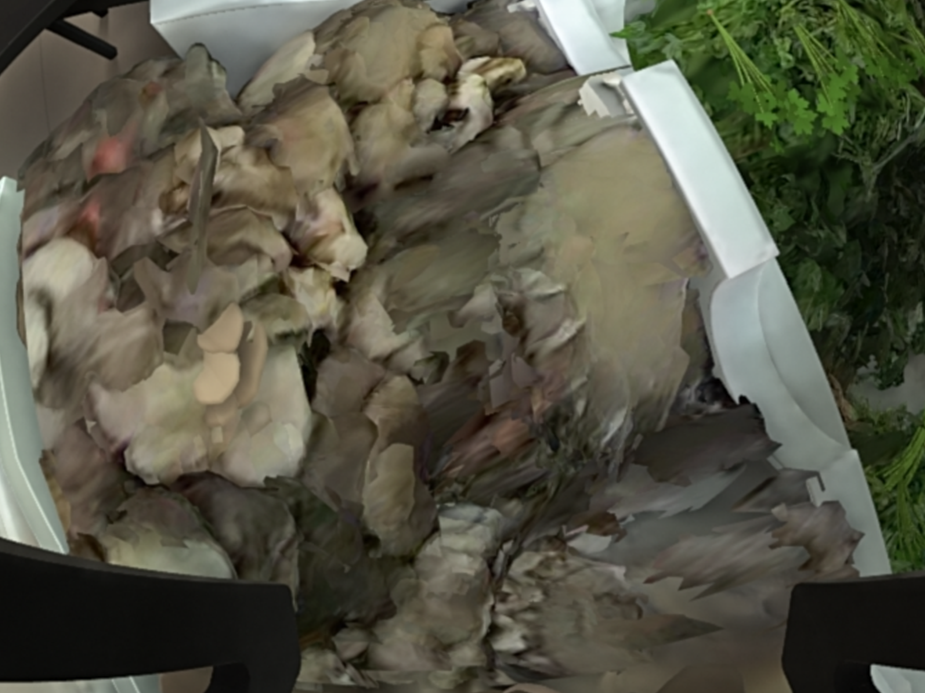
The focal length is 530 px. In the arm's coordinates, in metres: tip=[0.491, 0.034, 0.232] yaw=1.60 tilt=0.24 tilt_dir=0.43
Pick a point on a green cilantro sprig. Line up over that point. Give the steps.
Green cilantro sprig: at (885, 72)
Going straight down, the gripper lands at: (503, 378)
Error right in the image: about 0.285 m
Error up in the image: about 0.191 m
Image right, in the arm's axes = (cos(yaw), sin(yaw)) = (cos(1.60), sin(1.60)) = (-0.029, 1.000)
Image up, in the arm's axes = (-sin(yaw), cos(yaw)) = (-1.000, -0.029)
Move = error right * image right + error up * image up = 0.285 * (-0.029, 1.000) + 0.191 * (-1.000, -0.029) = (-0.199, 0.279) m
Target = tip + move = (0.491, 0.034) + (-0.199, 0.279) = (0.292, 0.313) m
Distance to move = sqrt((-0.199)^2 + 0.279^2) = 0.343 m
Lined up to begin with (within 0.02 m)? 0.343 >= 0.02, so no
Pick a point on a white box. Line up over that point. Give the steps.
White box: at (732, 237)
Going straight down, the gripper lands at: (503, 378)
Error right in the image: about 0.090 m
Error up in the image: about 0.056 m
Image right, in the arm's axes = (cos(yaw), sin(yaw)) = (cos(1.60), sin(1.60)) = (-0.029, 1.000)
Image up, in the arm's axes = (-sin(yaw), cos(yaw)) = (-1.000, -0.029)
Move = error right * image right + error up * image up = 0.090 * (-0.029, 1.000) + 0.056 * (-1.000, -0.029) = (-0.059, 0.088) m
Target = tip + move = (0.491, 0.034) + (-0.059, 0.088) = (0.432, 0.122) m
Distance to move = sqrt((-0.059)^2 + 0.088^2) = 0.106 m
Lined up to begin with (within 0.02 m)? 0.106 >= 0.02, so no
